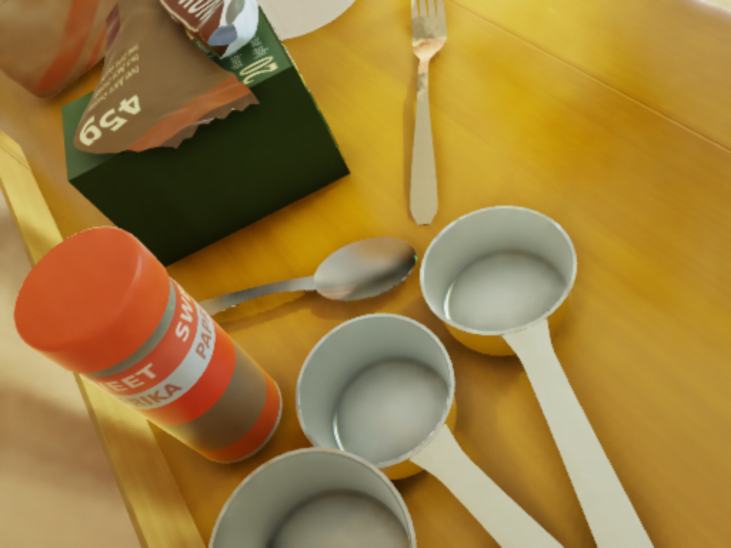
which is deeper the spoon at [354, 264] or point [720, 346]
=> The spoon at [354, 264] is further.
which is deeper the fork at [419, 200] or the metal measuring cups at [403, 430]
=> The fork is further.
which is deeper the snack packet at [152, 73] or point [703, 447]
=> The snack packet at [152, 73] is further.
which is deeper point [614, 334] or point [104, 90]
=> Point [104, 90] is further.
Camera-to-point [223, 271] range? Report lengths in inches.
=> 14.1 inches.
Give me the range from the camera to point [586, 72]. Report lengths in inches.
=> 14.1 inches, roughly.
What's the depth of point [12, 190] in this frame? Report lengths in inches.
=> It's 15.7 inches away.
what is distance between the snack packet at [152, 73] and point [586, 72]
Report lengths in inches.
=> About 9.1 inches.
